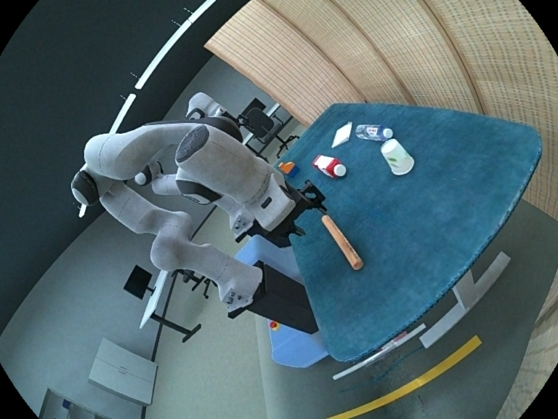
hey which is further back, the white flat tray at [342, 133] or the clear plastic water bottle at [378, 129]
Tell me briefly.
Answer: That's the white flat tray.
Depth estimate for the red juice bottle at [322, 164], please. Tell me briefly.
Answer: 825 mm.
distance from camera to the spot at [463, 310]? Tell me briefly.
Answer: Close to 665 mm.
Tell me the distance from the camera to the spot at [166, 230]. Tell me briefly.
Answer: Estimated at 621 mm.
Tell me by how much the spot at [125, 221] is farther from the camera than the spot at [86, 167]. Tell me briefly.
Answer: About 150 mm further away.
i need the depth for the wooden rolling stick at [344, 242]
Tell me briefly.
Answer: Maybe 546 mm.
